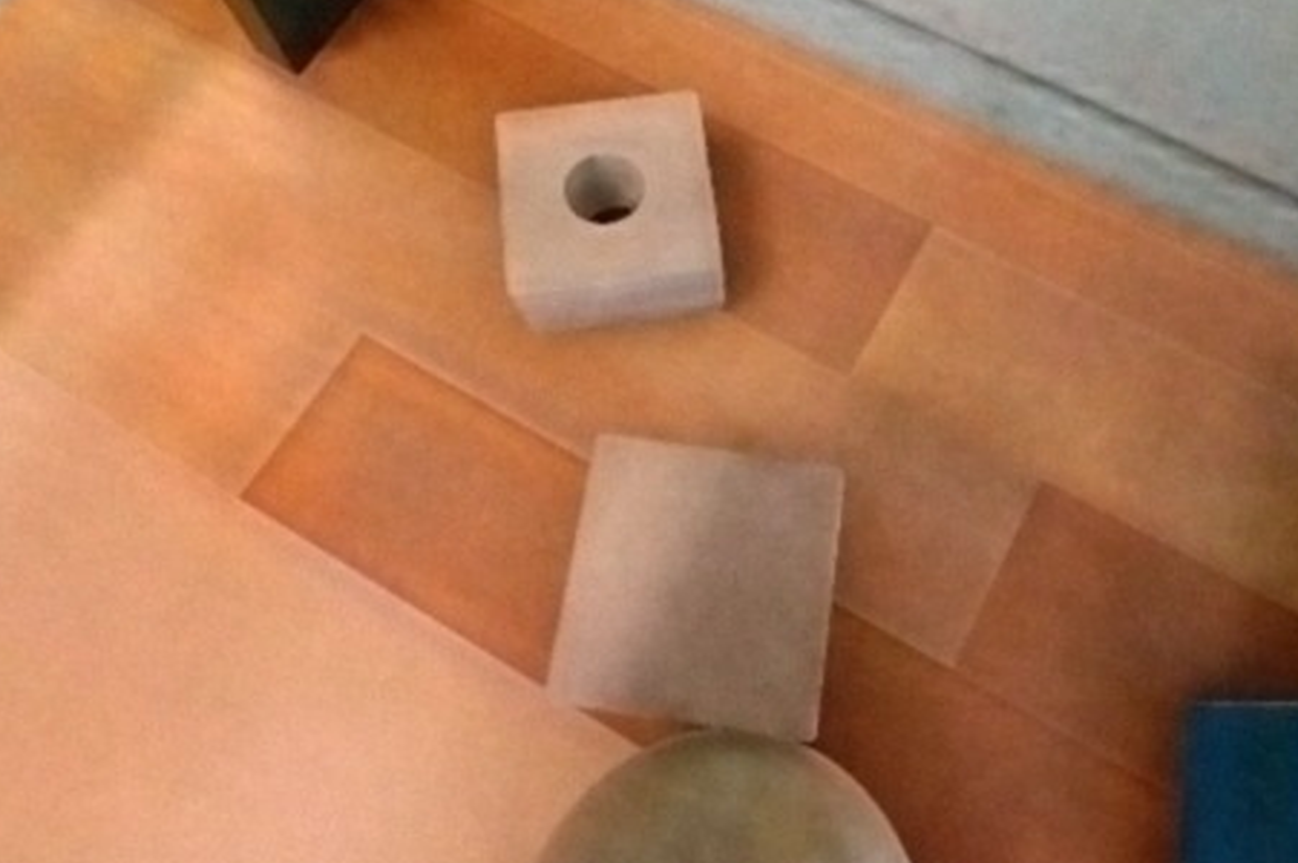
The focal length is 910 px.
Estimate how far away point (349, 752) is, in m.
0.119
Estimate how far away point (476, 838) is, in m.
0.116
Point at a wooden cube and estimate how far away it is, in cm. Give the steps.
Location: (672, 573)
Endpoints: (678, 721), (720, 449)
Apparent span = √((720 - 678)² + (721 - 449)²) = 275 px
Actual span ≈ 2.9 cm
Distance from the camera = focal length · actual span / apparent span = 910 · 2.9 / 275 = 9.6 cm
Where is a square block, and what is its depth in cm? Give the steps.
Location: (674, 274)
Endpoints: (594, 100), (620, 321)
Apparent span = √((620 - 594)² + (321 - 100)²) = 223 px
Actual span ≈ 3.2 cm
Distance from the camera = focal length · actual span / apparent span = 910 · 3.2 / 223 = 13.1 cm
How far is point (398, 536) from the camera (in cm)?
12.8
